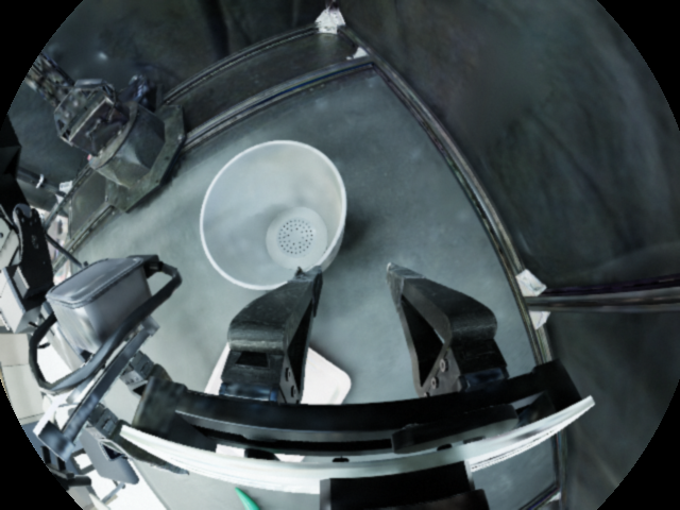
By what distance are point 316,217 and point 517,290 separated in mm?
271

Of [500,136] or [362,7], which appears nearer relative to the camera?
[500,136]

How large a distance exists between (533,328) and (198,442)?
0.346 m

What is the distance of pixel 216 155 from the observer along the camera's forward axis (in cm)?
31.7

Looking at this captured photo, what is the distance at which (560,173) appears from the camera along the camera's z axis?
0.166 meters

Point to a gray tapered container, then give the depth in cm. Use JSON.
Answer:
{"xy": [257, 193], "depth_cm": 25.2}

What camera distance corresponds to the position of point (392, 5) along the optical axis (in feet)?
0.719

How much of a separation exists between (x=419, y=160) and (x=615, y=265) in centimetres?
27.0

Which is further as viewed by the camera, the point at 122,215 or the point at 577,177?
the point at 122,215

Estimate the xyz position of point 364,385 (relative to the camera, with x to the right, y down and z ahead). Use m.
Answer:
(0.029, 0.151, 0.261)

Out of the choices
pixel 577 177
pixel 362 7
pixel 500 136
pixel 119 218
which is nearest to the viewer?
pixel 577 177

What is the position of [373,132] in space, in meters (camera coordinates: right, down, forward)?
(0.046, -0.167, 0.310)

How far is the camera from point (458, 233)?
281mm

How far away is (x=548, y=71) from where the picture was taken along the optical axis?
0.376 ft

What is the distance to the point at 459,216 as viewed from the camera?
0.933 ft

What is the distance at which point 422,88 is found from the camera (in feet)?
1.020

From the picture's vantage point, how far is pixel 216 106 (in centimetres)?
34.2

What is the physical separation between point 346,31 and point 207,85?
286 mm
